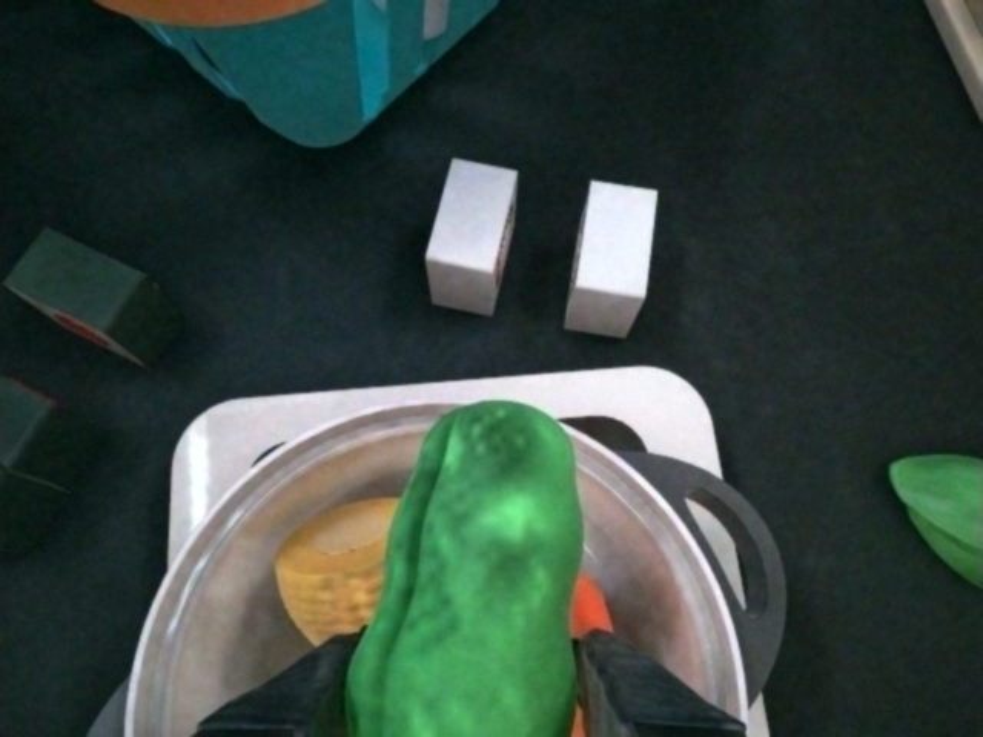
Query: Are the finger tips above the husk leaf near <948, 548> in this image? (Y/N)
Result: N.
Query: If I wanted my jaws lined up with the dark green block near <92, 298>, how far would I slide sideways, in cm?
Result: Looks like 11.4 centimeters left.
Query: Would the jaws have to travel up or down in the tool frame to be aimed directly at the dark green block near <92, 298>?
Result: Go up.
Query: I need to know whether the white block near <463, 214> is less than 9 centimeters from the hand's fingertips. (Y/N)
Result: N.
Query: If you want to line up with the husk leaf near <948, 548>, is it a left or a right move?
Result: The husk leaf near <948, 548>? right.
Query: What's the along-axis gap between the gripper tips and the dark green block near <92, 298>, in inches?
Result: Around 5.0 inches forward.
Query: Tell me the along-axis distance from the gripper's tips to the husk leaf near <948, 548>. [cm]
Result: The husk leaf near <948, 548>: 10.9 centimeters.
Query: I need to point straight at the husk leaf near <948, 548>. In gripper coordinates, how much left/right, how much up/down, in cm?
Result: Shift 14.4 centimeters right and 5.8 centimeters down.
